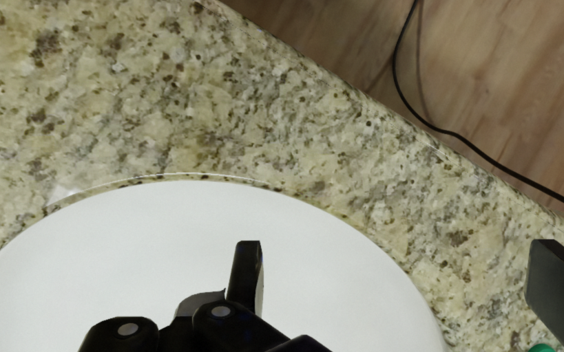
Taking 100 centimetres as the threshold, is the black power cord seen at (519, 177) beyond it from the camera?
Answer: nope
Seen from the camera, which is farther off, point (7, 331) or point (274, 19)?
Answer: point (274, 19)
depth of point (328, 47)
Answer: 121.9 centimetres
